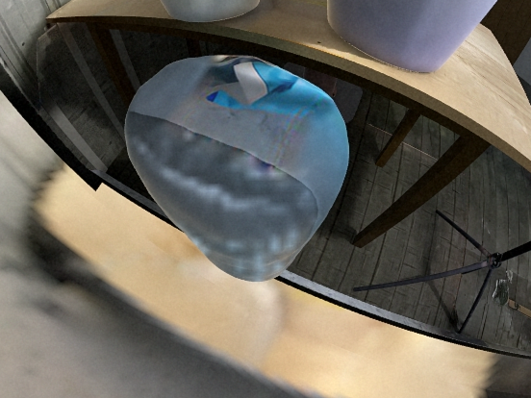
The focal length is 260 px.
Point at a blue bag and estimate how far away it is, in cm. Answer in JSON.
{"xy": [273, 137], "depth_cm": 25.0}
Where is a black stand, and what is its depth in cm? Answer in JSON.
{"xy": [496, 260], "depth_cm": 44.6}
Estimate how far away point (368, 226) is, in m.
0.786
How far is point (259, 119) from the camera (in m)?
0.258
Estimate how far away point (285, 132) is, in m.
0.254
